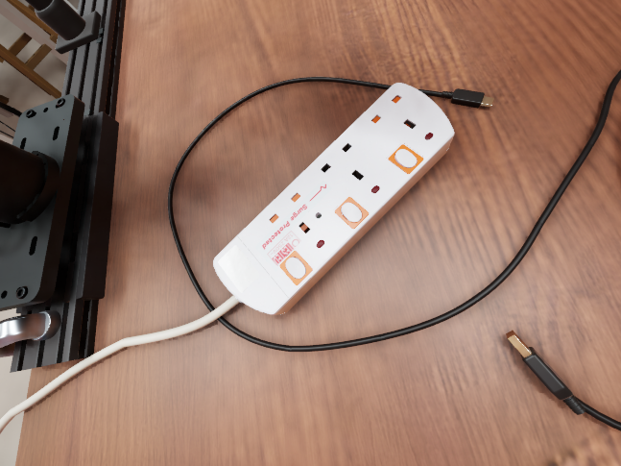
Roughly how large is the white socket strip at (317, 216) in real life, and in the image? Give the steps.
Physical span ≈ 19.9 cm
Edges: (236, 298), (433, 101)
Apparent span = √((433 - 236)² + (298 - 101)²) = 279 px
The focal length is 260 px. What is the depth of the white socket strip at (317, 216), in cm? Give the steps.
Depth = focal length × physical span / apparent span = 260 × 19.9 / 279 = 18.5 cm
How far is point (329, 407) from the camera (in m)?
0.171
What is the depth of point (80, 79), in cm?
31.1
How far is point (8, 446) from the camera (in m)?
1.065
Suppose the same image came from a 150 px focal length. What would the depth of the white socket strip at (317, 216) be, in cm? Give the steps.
Depth = focal length × physical span / apparent span = 150 × 19.9 / 279 = 10.7 cm
